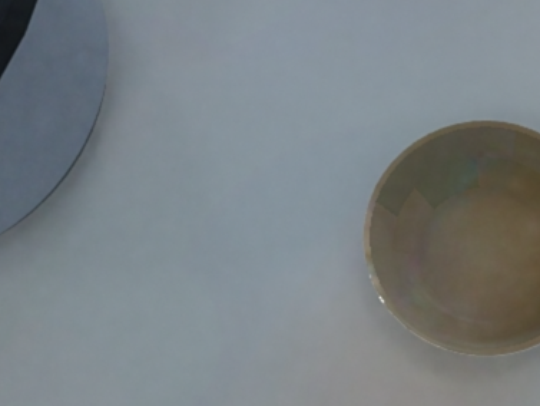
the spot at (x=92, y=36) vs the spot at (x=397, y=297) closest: The spot at (x=397, y=297).
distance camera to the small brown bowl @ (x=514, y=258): 508 mm.
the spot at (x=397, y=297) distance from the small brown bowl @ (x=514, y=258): 70 mm.
